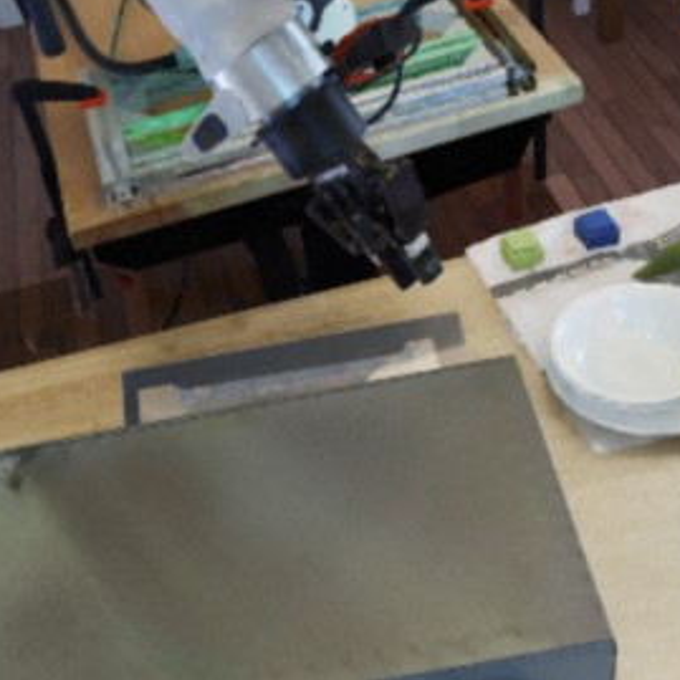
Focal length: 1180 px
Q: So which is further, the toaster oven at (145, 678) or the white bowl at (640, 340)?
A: white bowl
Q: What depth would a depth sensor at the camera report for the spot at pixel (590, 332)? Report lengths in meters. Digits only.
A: 0.993
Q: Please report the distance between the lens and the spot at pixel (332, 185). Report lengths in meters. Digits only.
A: 0.929
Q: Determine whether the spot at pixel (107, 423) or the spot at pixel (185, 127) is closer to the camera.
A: spot at pixel (107, 423)
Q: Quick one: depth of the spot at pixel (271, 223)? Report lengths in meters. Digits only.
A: 1.394
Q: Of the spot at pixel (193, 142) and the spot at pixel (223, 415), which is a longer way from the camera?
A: spot at pixel (193, 142)
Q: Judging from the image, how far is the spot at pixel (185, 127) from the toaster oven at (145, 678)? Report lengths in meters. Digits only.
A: 0.876
